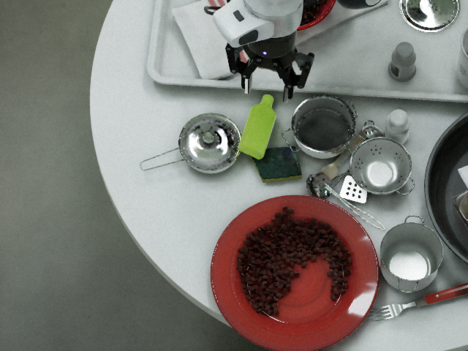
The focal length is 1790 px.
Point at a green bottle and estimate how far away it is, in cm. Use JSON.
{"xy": [252, 144], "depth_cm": 280.1}
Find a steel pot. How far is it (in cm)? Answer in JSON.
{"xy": [319, 134], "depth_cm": 284.9}
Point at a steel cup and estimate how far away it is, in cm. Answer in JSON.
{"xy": [403, 266], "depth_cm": 275.6}
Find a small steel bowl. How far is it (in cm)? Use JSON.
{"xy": [378, 171], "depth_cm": 281.3}
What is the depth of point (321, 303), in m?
2.732
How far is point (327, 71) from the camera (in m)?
2.891
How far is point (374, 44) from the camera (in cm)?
290.9
